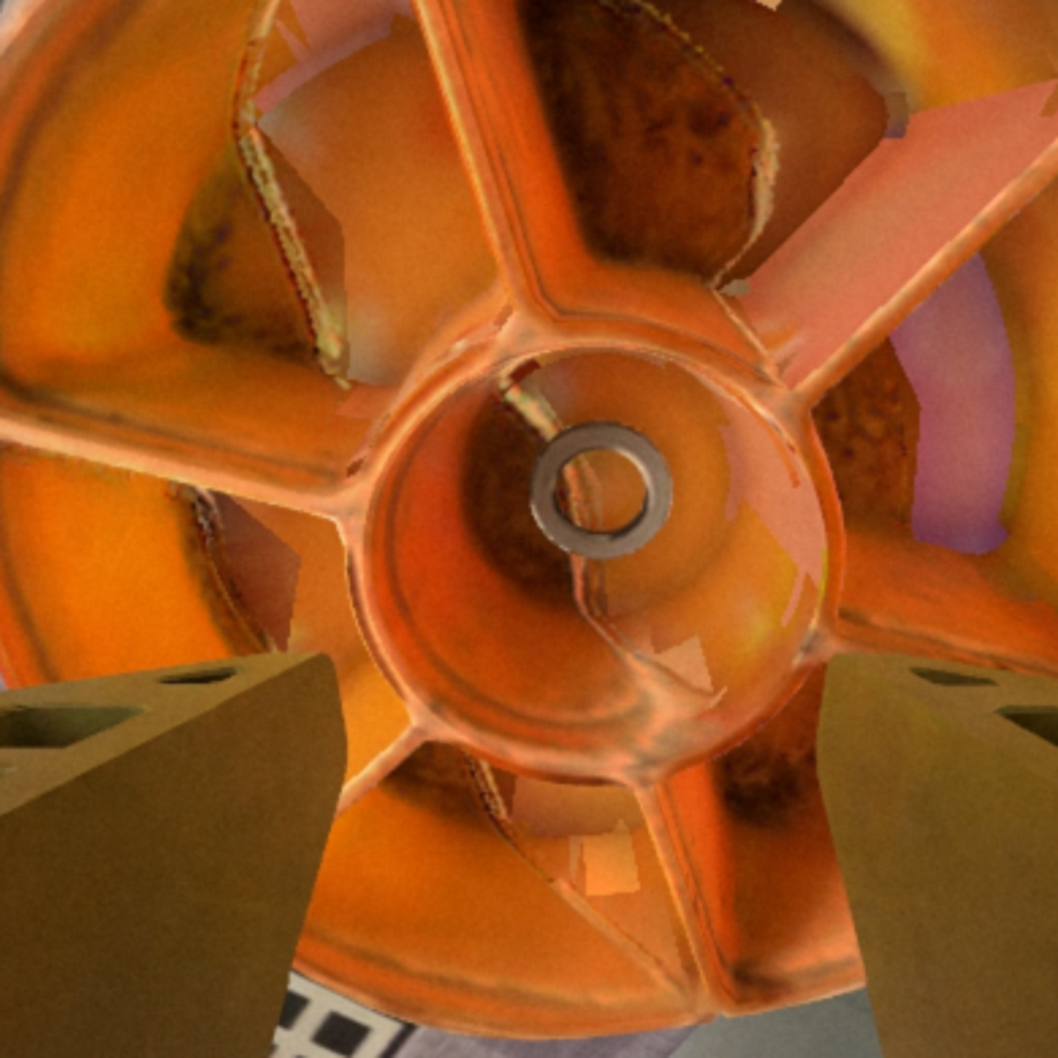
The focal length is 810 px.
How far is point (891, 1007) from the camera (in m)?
0.064
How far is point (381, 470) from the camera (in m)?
0.119
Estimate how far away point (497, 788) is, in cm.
19.9
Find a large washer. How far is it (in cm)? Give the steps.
Position in the image: (657, 495)
Edge pixels: (529, 489), (672, 489)
Size in pixels = 672 - 529 = 143 px
Physical size ~ 3.0 cm
Distance = focal length * physical size / size in pixels = 810 * 3.0 / 143 = 17.0 cm
